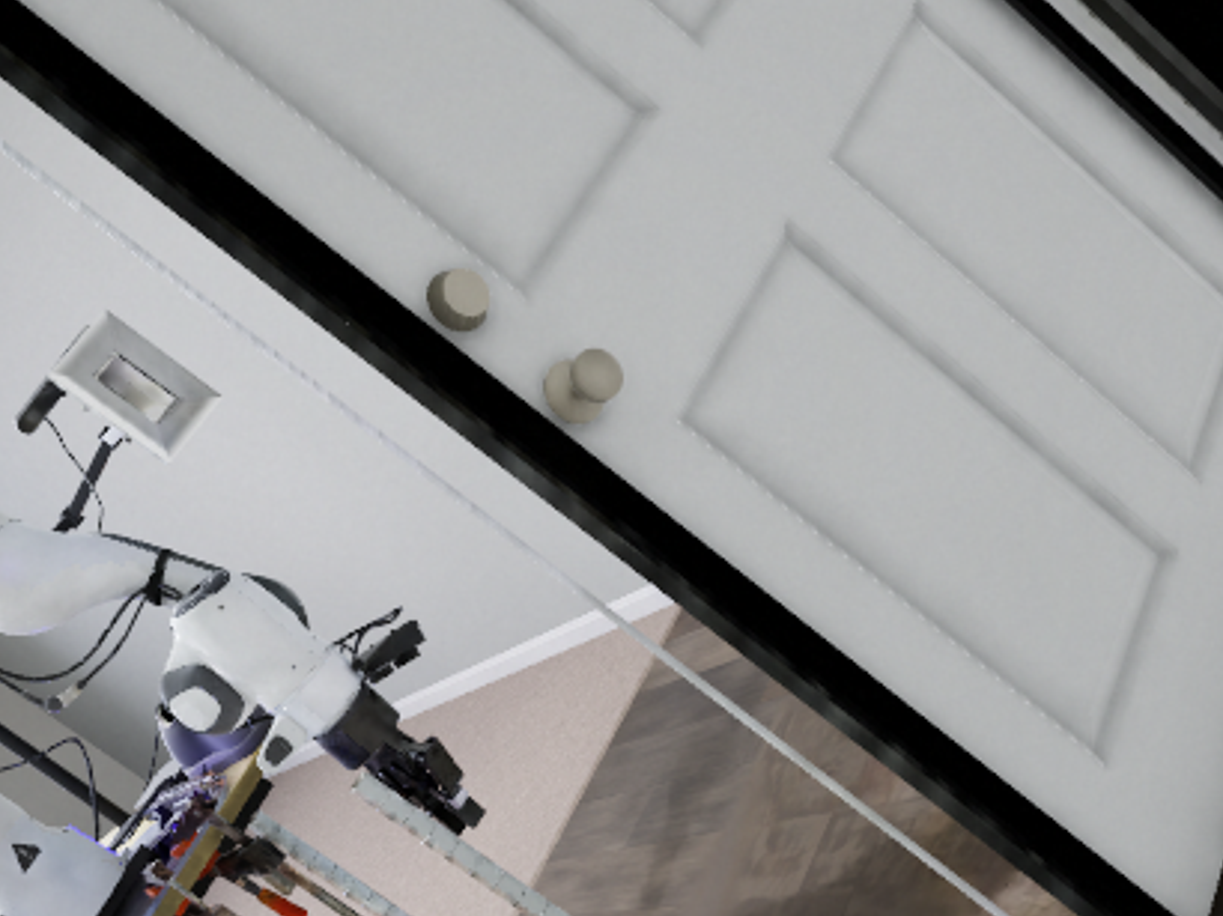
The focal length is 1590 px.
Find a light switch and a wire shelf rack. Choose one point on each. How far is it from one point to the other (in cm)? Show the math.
Light switch: pixel (108, 389), depth: about 136.7 cm
Wire shelf rack: pixel (395, 807), depth: about 138.6 cm
Offset across the image: about 43.8 cm
Depth offset = 138.6 - 136.7 = 1.9 cm
Distance = sqrt(offset across the image^2 + depth offset^2) = sqrt(43.8^2 + 1.9^2) = 43.8 cm
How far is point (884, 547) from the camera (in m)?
1.634
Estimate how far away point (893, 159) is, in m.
1.816
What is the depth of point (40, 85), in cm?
137.2
